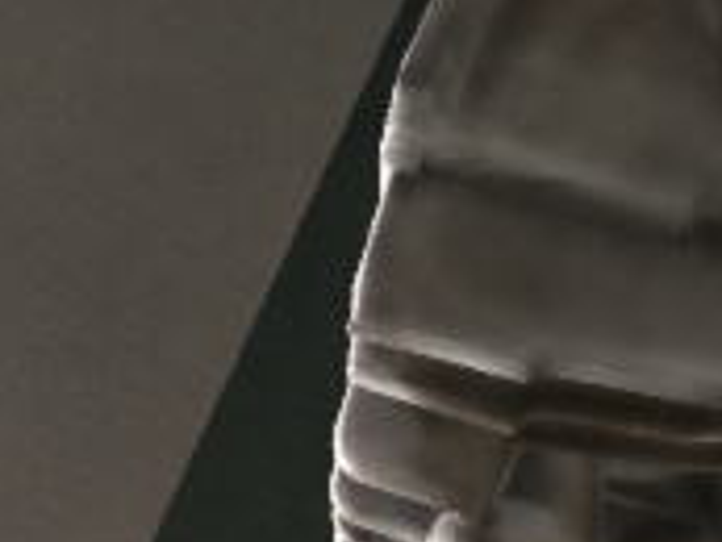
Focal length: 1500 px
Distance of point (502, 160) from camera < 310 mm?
Yes.

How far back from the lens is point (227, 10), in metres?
Around 1.267 m.

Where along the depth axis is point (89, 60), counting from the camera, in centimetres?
Around 120.3 cm.

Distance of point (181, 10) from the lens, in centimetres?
Around 125.5 cm.

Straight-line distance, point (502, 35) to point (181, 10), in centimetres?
Around 111.6 cm.

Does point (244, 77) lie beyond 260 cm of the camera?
No.

